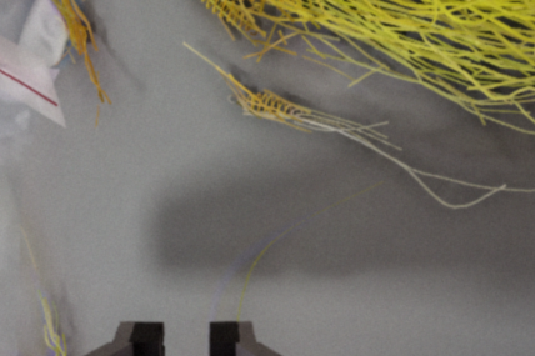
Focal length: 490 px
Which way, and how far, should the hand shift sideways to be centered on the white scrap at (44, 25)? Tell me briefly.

Something like 56 mm to the left.

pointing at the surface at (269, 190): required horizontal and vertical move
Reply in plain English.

33 mm to the right and 43 mm up, then it's aligned.

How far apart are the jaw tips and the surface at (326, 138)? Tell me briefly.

Close to 99 mm.

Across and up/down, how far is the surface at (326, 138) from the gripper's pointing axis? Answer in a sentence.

The in-plane displacement from the gripper axis to the surface at (326, 138) amounts to 57 mm to the right and 66 mm up.

